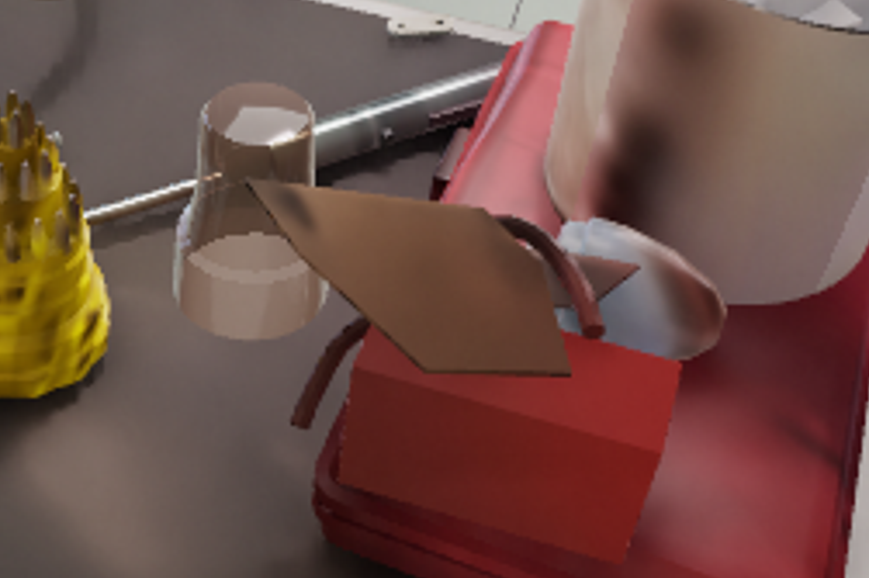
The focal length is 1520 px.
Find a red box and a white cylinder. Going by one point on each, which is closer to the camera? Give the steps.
Red box: at (562, 403), depth ≈ 32.9 cm
White cylinder: at (798, 64), depth ≈ 36.3 cm
Comparison: 32.9 < 36.3
Closer to the camera: red box
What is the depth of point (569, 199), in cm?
42.5
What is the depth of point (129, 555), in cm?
39.3
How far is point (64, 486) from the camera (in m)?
0.41
